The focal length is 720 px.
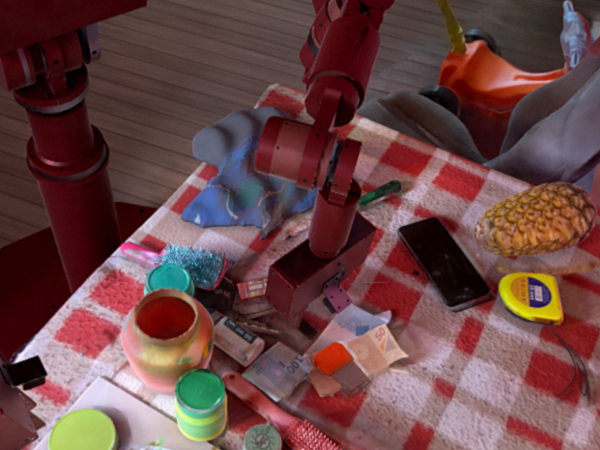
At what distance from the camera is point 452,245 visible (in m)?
1.138

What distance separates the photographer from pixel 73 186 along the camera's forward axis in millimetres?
1248

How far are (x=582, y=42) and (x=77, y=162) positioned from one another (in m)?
1.543

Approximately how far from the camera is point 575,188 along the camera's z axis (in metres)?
1.113

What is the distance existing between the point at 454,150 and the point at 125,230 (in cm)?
97.0

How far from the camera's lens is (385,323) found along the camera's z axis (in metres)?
1.034

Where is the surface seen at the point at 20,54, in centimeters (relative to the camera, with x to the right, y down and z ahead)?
(-40.6, -24.8, 104.6)

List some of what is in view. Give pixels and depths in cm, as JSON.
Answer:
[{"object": "small yellow pineapple", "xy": [509, 225], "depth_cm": 108.4}, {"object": "orange ride-on toy", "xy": [486, 87], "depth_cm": 241.5}]

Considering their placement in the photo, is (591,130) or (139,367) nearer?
(139,367)

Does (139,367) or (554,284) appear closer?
(139,367)

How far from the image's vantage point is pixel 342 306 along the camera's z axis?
2.964 feet

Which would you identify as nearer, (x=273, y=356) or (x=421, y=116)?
(x=273, y=356)

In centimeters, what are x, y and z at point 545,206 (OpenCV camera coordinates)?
(36.0, -2.6, 109.0)

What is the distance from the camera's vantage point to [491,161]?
1561 millimetres

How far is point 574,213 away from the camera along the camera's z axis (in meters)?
1.090

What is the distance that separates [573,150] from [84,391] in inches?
40.10

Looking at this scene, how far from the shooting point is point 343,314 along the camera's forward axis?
3.424ft

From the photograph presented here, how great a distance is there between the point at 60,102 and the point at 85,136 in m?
0.108
